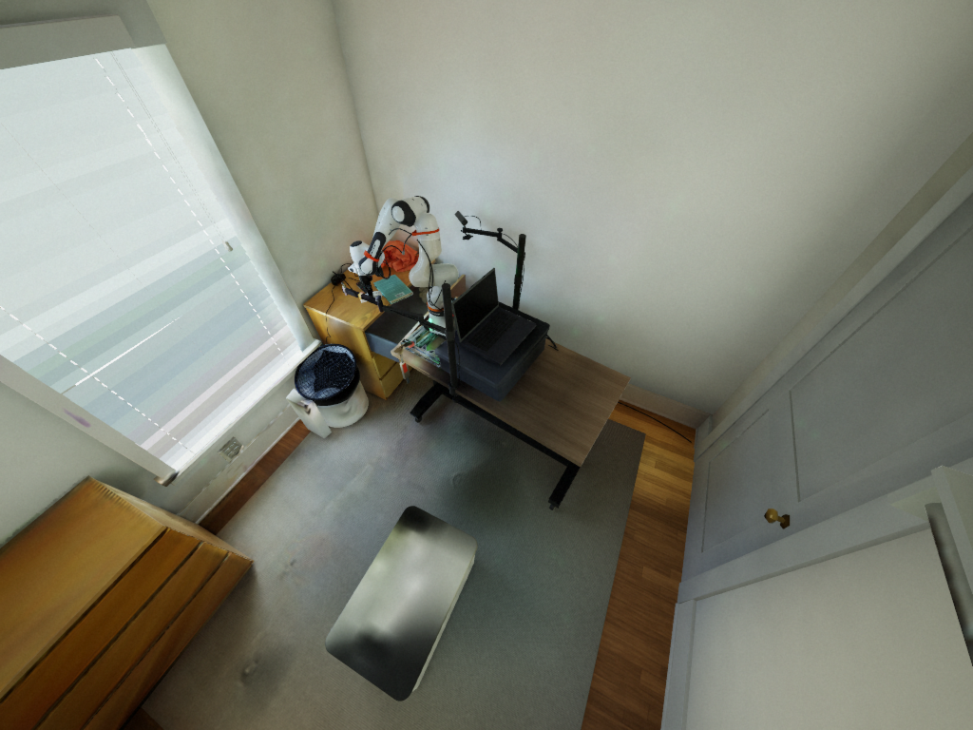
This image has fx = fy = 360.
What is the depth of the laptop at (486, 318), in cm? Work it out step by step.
Real span ≈ 37.4 cm
Edge pixels: (464, 291), (513, 350)
Apparent span = √((513 − 464)² + (350 − 291)²) = 77 px
Distance = focal length × real span / apparent span = 360 × 37.4 / 77 = 174.9 cm
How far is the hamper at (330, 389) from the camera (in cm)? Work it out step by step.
Real span ≈ 35.8 cm
Edge pixels: (315, 404), (358, 365)
Apparent span = √((358 − 315)² + (404 − 365)²) = 58 px
Distance = focal length × real span / apparent span = 360 × 35.8 / 58 = 222.2 cm
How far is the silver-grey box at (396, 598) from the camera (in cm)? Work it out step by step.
Real span ≈ 41.7 cm
Edge pixels: (361, 579), (443, 623)
Apparent span = √((443 − 361)² + (623 − 579)²) = 93 px
Distance = focal length × real span / apparent span = 360 × 41.7 / 93 = 161.4 cm
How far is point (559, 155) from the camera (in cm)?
179.3
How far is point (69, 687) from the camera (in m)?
1.304
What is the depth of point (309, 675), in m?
1.701
